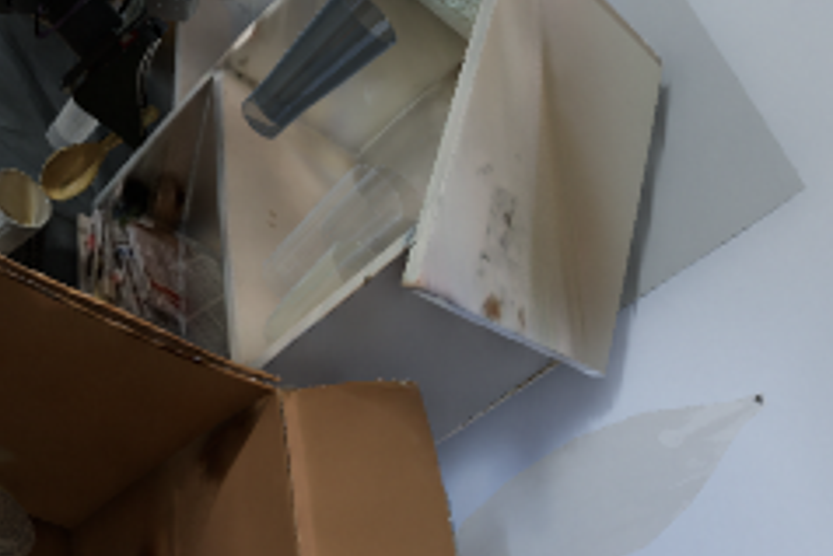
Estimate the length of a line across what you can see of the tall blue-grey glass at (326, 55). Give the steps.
True size ≈ 18.2 cm
Edges: (254, 129), (375, 7)
Size in pixels = √((375 - 254)² + (129 - 7)²) = 172 px
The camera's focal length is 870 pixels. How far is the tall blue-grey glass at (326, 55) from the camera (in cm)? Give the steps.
Distance from the camera = focal length × true size / size in pixels = 870 × 18.2 / 172 = 92.1 cm
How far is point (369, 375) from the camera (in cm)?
66.5
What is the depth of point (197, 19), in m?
1.105
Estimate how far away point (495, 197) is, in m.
0.617
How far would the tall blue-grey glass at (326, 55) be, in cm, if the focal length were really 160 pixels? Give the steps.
Distance from the camera = focal length × true size / size in pixels = 160 × 18.2 / 172 = 16.9 cm
